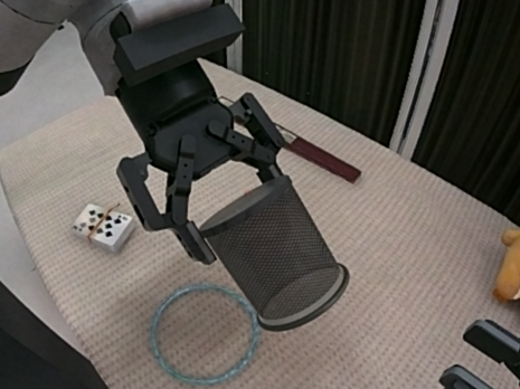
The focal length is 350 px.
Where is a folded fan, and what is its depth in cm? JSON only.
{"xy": [337, 164], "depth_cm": 58.7}
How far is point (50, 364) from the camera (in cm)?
49.2
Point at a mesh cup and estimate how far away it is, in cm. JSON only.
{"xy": [268, 221], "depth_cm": 24.1}
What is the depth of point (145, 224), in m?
0.25
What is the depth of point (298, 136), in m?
0.63
